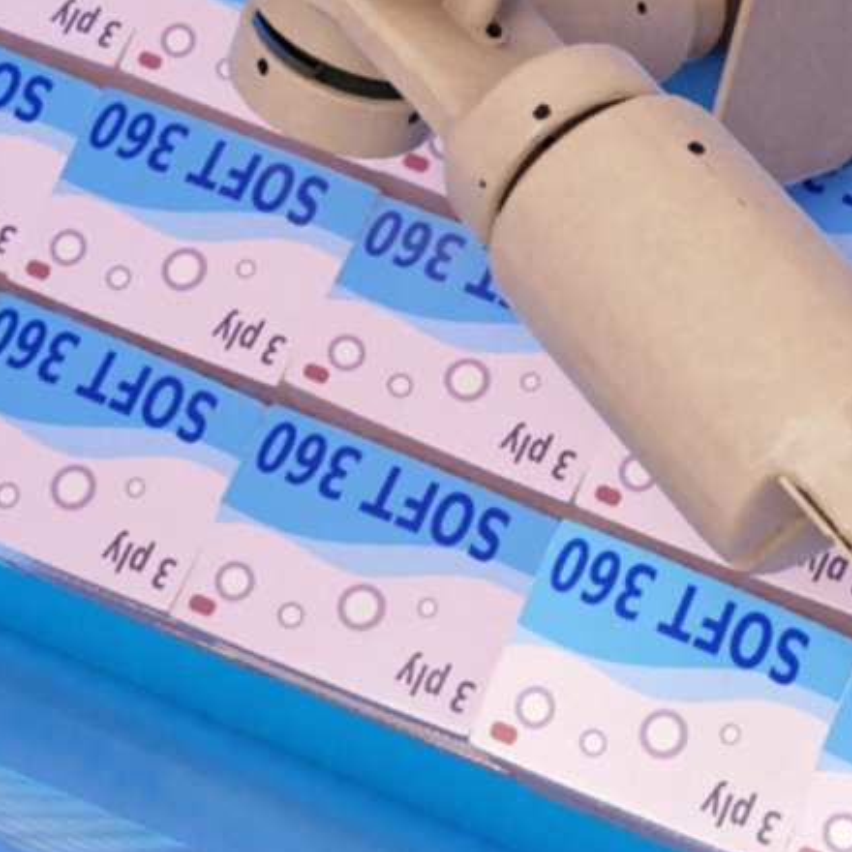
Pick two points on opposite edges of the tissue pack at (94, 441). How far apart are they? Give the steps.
True span ≈ 9.2 cm
Endpoints: (42, 567), (135, 346)
Apparent span = √((135 - 42)² + (567 - 346)²) = 240 px
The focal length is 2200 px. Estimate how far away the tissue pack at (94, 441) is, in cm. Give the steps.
Distance from the camera = focal length × true span / apparent span = 2200 × 9.2 / 240 = 84.3 cm
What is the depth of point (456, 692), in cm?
81.1
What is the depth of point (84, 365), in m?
0.85
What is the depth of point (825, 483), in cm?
45.3
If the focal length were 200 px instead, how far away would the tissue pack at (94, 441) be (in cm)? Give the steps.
Distance from the camera = focal length × true span / apparent span = 200 × 9.2 / 240 = 7.7 cm
